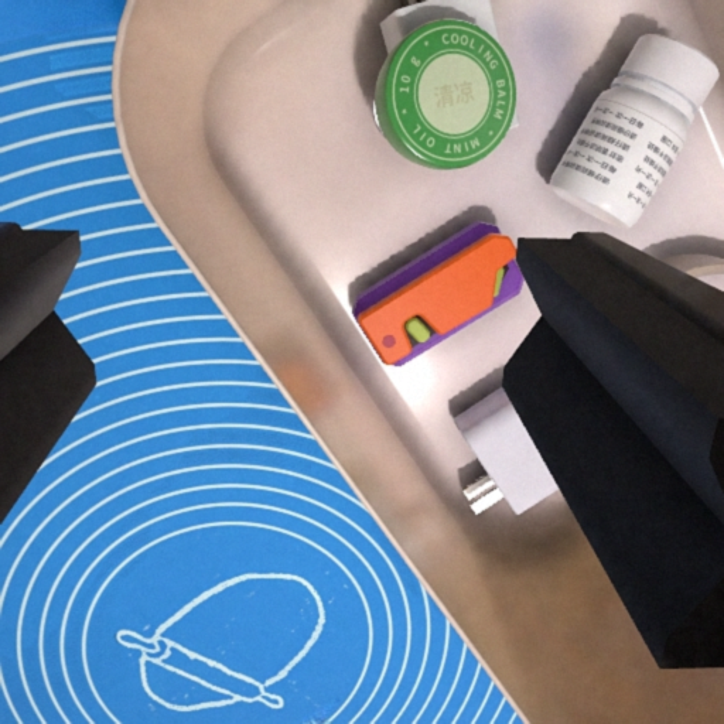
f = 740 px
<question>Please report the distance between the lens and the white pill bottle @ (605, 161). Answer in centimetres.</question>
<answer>26cm.</answer>
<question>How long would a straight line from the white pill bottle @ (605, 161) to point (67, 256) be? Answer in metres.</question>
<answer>0.22m</answer>
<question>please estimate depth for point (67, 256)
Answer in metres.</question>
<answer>Depth: 0.09m.</answer>
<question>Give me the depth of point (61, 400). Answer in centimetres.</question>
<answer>Estimated at 9cm.</answer>
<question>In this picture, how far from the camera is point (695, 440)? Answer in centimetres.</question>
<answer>I'd estimate 5cm.</answer>
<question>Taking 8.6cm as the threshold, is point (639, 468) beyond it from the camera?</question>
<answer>no</answer>
